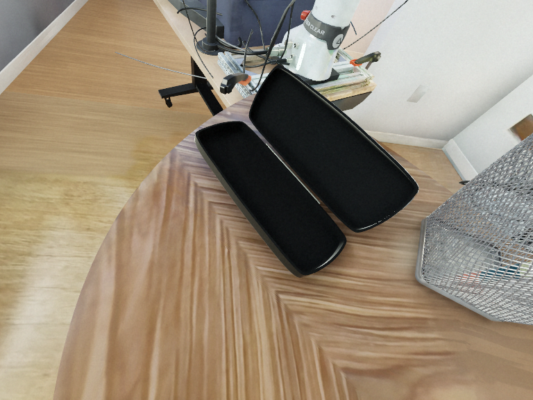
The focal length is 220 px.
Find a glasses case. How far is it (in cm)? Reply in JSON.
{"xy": [349, 169], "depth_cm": 18.2}
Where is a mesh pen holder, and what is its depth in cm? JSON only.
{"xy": [452, 260], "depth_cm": 14.8}
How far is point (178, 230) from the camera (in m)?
0.178
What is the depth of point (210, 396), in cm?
13.2
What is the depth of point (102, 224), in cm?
115.3
